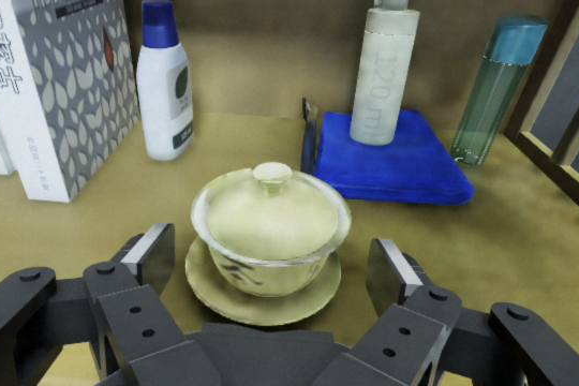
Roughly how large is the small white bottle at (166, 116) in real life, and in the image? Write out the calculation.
Real size ~ 10.2 cm
Opposite edges: (160, 48), (170, 160)
Size in pixels = sqrt((170 - 160)**2 + (160 - 48)**2) = 112 px
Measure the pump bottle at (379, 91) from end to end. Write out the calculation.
Real size ~ 10.5 cm
Opposite edges: (371, 144), (389, 34)
Size in pixels = sqrt((389 - 371)**2 + (144 - 34)**2) = 111 px
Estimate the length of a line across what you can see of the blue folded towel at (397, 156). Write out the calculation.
Real size ~ 14.0 cm
Opposite edges: (302, 145), (455, 163)
Size in pixels = sqrt((455 - 302)**2 + (163 - 145)**2) = 154 px
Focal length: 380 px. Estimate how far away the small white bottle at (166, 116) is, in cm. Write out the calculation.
Distance = focal length * real size / size in pixels = 380 * 10.2 / 112 = 34.6 cm
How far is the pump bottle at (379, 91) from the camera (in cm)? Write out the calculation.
Distance = focal length * real size / size in pixels = 380 * 10.5 / 111 = 35.9 cm
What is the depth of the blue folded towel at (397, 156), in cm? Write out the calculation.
Distance = focal length * real size / size in pixels = 380 * 14.0 / 154 = 34.5 cm
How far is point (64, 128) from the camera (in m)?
0.29
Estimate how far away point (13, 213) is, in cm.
29.2
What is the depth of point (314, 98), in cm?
45.1
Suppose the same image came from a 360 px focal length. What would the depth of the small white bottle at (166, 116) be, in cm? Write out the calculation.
Distance = focal length * real size / size in pixels = 360 * 10.2 / 112 = 32.8 cm
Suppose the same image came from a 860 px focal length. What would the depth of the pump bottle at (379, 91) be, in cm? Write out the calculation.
Distance = focal length * real size / size in pixels = 860 * 10.5 / 111 = 81.4 cm
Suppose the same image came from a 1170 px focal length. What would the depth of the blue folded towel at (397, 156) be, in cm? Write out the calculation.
Distance = focal length * real size / size in pixels = 1170 * 14.0 / 154 = 106.4 cm
